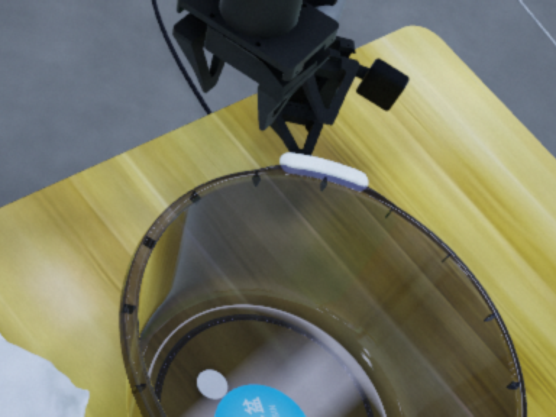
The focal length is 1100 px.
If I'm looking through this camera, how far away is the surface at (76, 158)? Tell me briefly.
Roughly 2.07 metres from the viewpoint.

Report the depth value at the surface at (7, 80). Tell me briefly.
I'd say 2.12 metres.

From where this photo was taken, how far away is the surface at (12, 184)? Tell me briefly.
It's 1.98 metres away.

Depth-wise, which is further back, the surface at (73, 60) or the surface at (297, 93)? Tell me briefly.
It would be the surface at (73, 60).

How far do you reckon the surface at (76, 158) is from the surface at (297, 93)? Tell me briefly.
Around 1.00 metres.

